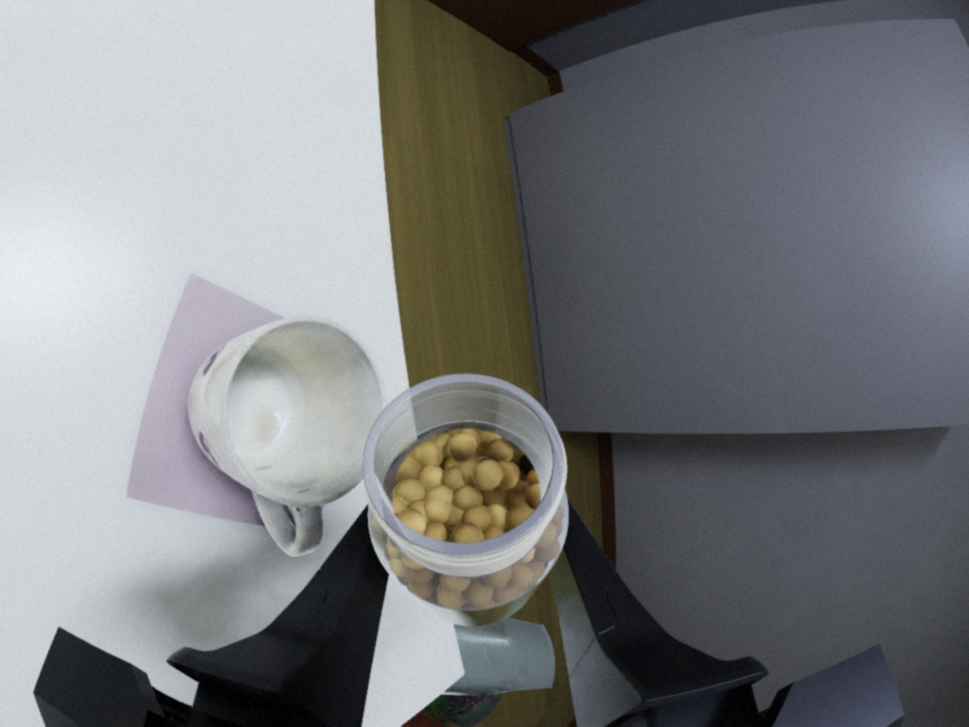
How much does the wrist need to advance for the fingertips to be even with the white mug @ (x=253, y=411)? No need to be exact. That'd be 8 centimetres.
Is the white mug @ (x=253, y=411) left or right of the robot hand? Looks like left.
